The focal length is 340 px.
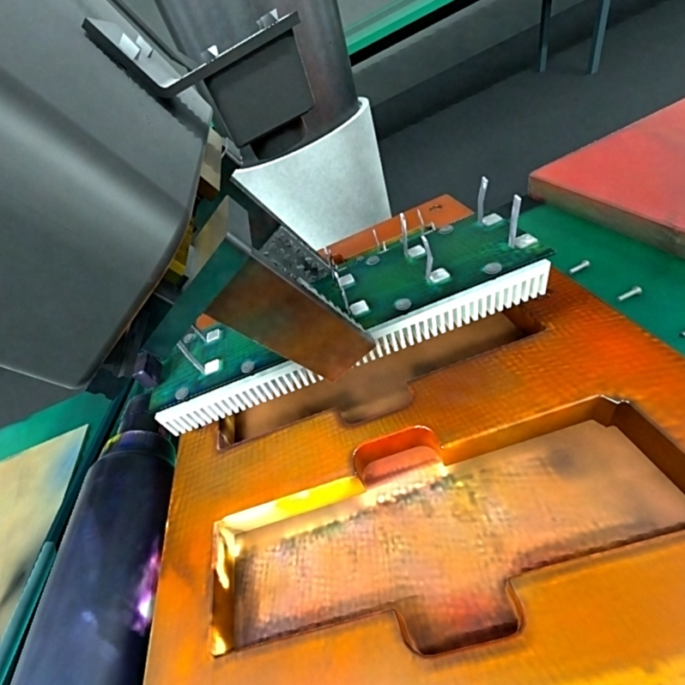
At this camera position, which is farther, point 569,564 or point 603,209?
point 603,209

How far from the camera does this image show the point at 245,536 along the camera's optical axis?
15.0 cm

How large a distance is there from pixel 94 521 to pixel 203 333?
101mm

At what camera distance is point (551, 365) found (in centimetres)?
15.3

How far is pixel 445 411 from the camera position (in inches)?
5.90

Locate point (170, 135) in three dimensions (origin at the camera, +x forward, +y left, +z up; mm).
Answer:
(72, 37, 43)

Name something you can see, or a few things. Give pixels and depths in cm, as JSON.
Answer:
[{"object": "green circuit board", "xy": [445, 269], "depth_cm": 14.1}]

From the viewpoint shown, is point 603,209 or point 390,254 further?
point 603,209

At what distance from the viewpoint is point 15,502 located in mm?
227

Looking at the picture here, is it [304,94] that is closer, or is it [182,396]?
[304,94]

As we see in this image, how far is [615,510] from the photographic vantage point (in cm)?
12.5

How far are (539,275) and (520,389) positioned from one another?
1.79 inches

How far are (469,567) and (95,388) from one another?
5.24 inches

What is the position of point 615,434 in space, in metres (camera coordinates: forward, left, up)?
(0.143, -0.105, -0.038)

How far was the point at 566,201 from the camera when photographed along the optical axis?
0.283 meters

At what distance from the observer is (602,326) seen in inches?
6.30

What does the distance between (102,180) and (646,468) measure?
0.589 ft

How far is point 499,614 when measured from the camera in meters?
0.111
